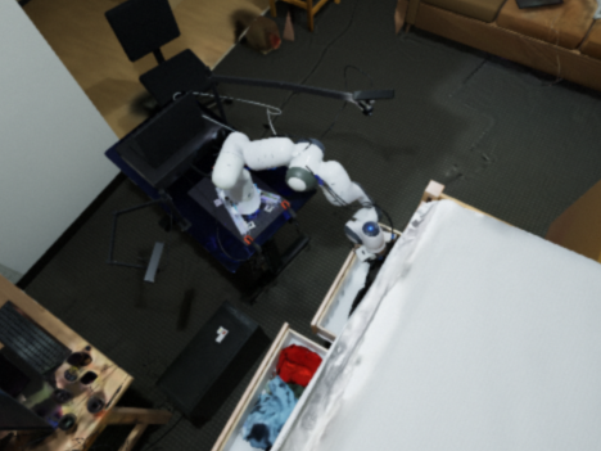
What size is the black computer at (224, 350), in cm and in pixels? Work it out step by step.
Real span: about 53.5 cm
Endpoints: (178, 406), (251, 318)
Span in the image = sqrt((251 - 178)^2 + (406 - 318)^2) = 114 px
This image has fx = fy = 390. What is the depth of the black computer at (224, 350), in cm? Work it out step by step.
Distance from the camera = focal length * real span / span in the image = 390 * 53.5 / 114 = 183.0 cm
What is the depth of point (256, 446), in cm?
163.0
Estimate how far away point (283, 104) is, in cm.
318.1
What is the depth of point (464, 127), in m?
2.94
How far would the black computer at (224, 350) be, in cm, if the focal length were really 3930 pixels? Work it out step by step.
Distance from the camera = focal length * real span / span in the image = 3930 * 53.5 / 114 = 1844.3 cm
